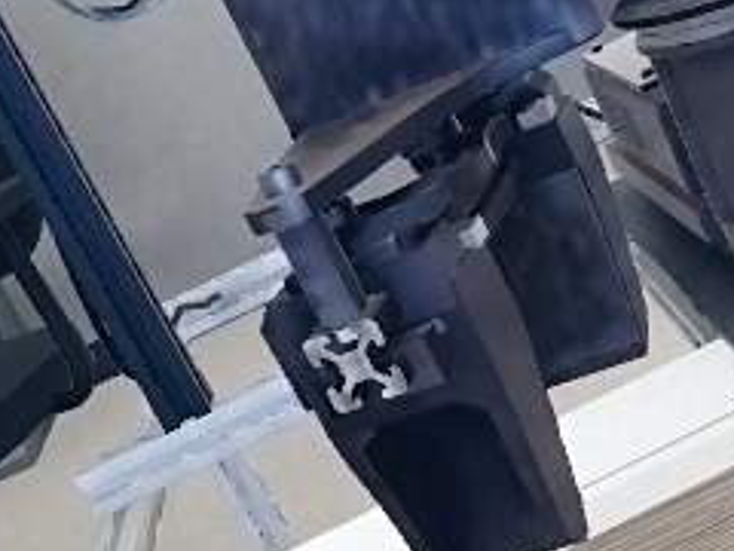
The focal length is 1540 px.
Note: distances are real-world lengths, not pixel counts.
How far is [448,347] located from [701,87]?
0.882 ft

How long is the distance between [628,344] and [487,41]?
7.6cm

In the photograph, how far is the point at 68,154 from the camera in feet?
1.974

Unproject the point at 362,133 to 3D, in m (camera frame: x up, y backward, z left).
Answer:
(0.018, -0.197, 0.000)

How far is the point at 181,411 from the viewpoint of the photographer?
2.082 ft

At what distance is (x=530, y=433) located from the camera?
199mm

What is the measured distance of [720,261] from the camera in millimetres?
497

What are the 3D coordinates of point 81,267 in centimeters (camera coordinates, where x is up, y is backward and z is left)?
(0.3, -61.1, 10.9)

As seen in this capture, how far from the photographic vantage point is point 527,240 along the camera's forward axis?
257 mm

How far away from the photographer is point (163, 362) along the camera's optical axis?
24.76 inches

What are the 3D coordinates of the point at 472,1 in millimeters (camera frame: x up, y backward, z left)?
(36, -202, -14)

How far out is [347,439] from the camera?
203 millimetres

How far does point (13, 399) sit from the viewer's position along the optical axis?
191.0 centimetres

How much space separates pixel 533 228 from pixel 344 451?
6.8 centimetres

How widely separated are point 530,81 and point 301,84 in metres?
0.054

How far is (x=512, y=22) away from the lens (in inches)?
7.95
